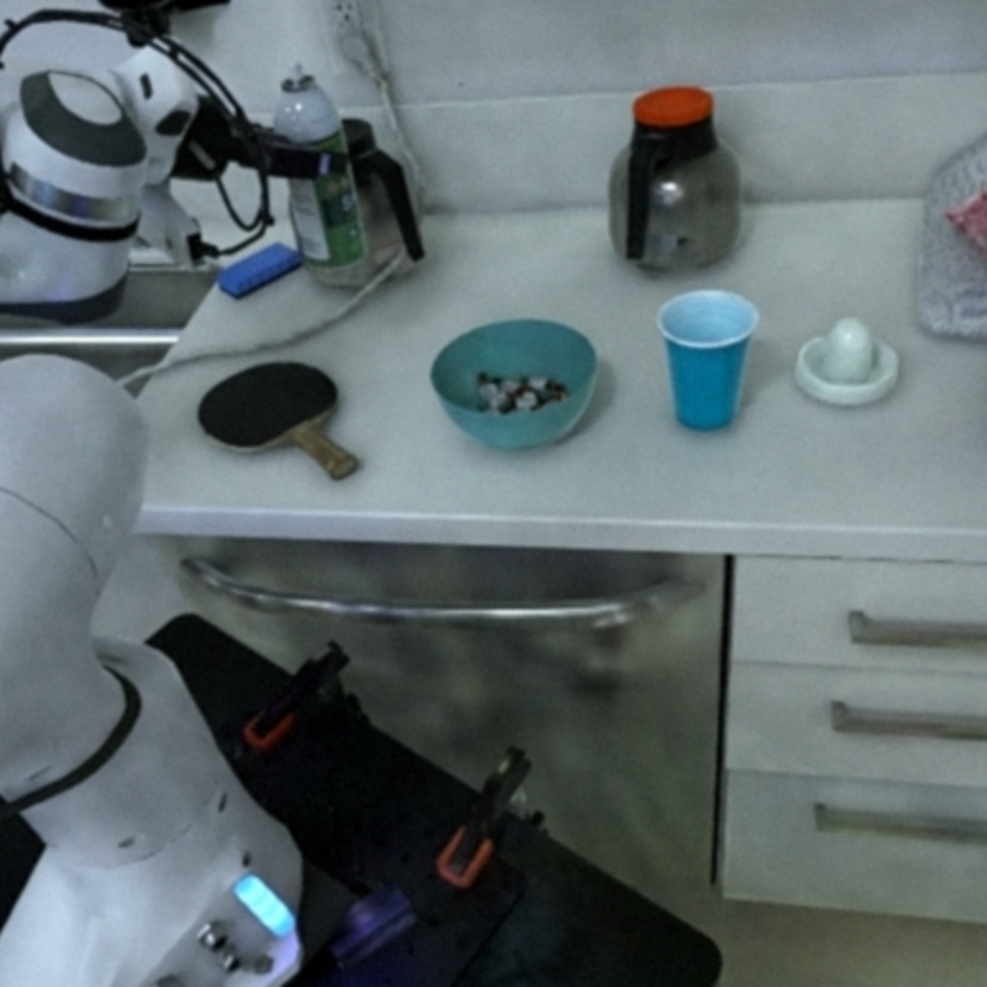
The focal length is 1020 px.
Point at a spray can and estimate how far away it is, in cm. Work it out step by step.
Pixel: (326, 216)
Endpoints: (298, 226), (358, 212)
Apparent size = √((358 − 298)² + (226 − 212)²) = 62 px
Physical size ≈ 6.3 cm
Distance from the camera = focal length × physical size ÷ apparent size = 1020 × 6.3 ÷ 62 = 103.6 cm
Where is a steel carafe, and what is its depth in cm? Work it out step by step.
Pixel: (669, 222)
Endpoints: (674, 126), (674, 272)
Apparent size = 272 − 126 = 146 px
Physical size ≈ 16.8 cm
Distance from the camera = focal length × physical size ÷ apparent size = 1020 × 16.8 ÷ 146 = 117.4 cm
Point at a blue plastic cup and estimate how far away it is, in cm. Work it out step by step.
Pixel: (706, 351)
Endpoints: (707, 291), (707, 431)
Apparent size = 431 − 291 = 140 px
Physical size ≈ 13.8 cm
Distance from the camera = focal length × physical size ÷ apparent size = 1020 × 13.8 ÷ 140 = 100.5 cm
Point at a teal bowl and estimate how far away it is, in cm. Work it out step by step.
Pixel: (522, 350)
Endpoints: (432, 385), (592, 385)
Apparent size = 592 − 432 = 160 px
Physical size ≈ 16.8 cm
Distance from the camera = focal length × physical size ÷ apparent size = 1020 × 16.8 ÷ 160 = 107.1 cm
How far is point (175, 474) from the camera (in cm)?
109.4
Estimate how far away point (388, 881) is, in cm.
76.0
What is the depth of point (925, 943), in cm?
149.1
